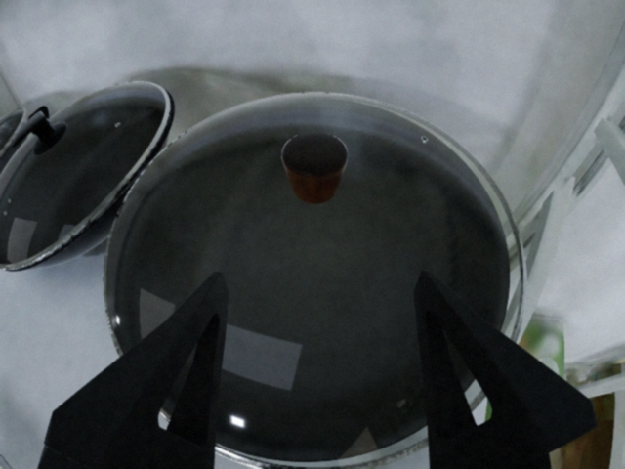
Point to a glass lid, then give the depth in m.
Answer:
(47, 201), 0.202 m

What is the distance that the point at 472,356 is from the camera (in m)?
0.064

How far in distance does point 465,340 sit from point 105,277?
220mm

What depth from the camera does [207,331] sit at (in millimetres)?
94

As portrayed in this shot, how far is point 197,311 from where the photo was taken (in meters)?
0.079

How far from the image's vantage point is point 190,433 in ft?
0.253

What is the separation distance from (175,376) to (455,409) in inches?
3.55

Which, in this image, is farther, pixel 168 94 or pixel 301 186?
pixel 168 94

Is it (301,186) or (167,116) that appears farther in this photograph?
(167,116)

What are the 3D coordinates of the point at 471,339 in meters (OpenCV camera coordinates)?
(0.042, 0.028, 0.066)

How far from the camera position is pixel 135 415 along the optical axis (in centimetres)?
4.3

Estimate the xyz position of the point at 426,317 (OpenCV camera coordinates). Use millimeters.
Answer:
(41, 30, 97)

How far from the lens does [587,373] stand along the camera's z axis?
2.614 ft

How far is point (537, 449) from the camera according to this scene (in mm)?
33

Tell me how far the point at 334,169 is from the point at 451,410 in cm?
12.2

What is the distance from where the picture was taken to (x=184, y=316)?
0.244ft

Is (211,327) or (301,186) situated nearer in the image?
(211,327)

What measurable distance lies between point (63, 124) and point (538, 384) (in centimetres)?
44.2
